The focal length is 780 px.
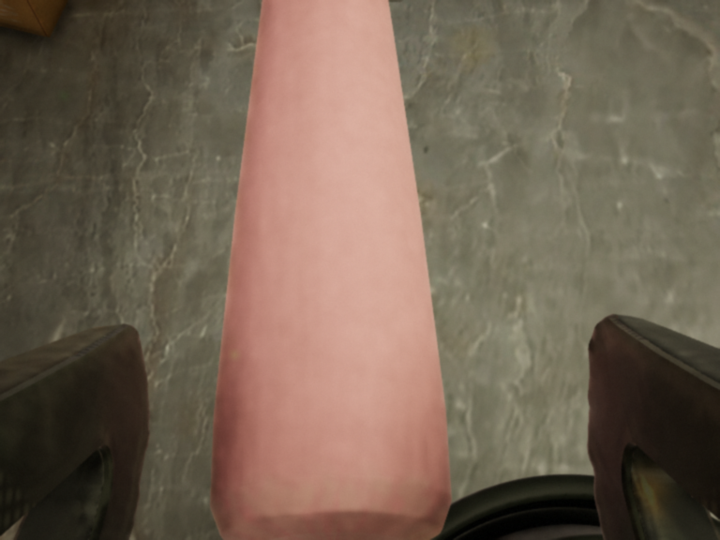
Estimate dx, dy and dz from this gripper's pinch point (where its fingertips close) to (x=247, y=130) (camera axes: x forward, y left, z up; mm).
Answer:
(17, 16, 29)

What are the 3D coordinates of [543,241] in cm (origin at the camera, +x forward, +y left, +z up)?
(28.3, -6.6, 1.0)

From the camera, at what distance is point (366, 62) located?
104mm

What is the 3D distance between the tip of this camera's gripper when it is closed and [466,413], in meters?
0.18

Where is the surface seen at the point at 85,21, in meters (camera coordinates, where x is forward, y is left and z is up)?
(0.315, 0.110, 0.100)

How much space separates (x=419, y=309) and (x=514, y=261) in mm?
198

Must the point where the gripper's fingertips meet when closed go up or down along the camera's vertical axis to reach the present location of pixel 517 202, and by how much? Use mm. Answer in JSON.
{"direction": "up", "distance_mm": 36}

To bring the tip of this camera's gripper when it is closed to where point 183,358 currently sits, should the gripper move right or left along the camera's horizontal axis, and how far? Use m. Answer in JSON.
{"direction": "left", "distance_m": 0.061}

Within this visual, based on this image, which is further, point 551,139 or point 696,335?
point 551,139

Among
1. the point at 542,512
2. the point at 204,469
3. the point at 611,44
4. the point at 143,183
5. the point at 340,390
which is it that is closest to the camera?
the point at 340,390

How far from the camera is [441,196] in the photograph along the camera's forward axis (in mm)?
289

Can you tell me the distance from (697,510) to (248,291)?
5.1 cm

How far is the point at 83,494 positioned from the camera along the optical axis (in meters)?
0.07

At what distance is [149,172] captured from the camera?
291mm

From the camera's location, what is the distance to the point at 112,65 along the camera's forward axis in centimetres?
30.8

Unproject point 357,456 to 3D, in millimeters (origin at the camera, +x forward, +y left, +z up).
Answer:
(75, 0, -18)

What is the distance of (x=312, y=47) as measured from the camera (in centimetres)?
10.4

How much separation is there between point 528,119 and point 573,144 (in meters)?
0.02

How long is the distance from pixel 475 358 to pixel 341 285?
0.19m

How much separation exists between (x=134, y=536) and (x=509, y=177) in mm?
179

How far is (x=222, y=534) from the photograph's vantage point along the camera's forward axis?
0.268ft

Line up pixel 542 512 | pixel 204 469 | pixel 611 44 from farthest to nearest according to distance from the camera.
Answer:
pixel 611 44, pixel 204 469, pixel 542 512

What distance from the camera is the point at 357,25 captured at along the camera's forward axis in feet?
0.35

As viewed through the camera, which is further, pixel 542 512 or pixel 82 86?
pixel 82 86

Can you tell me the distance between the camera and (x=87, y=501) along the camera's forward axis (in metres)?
0.07
